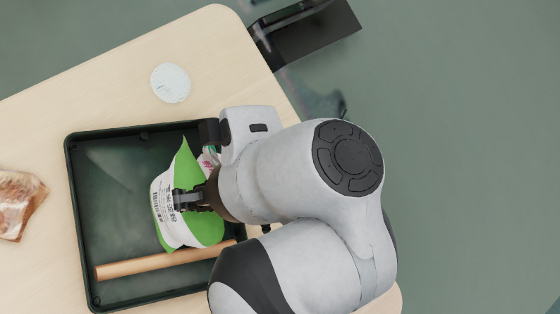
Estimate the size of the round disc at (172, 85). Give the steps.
Real size ~ 7.6 cm
Edges: (155, 68), (185, 98)
Apparent size = sqrt((185 - 155)**2 + (98 - 68)**2) = 42 px
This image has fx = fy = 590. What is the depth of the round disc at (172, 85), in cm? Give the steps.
Distance from the camera = focal length * real size / apparent size = 590 * 7.6 / 42 = 106.8 cm
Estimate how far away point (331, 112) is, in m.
2.068
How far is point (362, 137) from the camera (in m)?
0.510
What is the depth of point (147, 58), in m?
1.059
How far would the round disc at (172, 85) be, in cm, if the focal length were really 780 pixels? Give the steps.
Distance from the camera = focal length * real size / apparent size = 780 * 7.6 / 42 = 141.1 cm
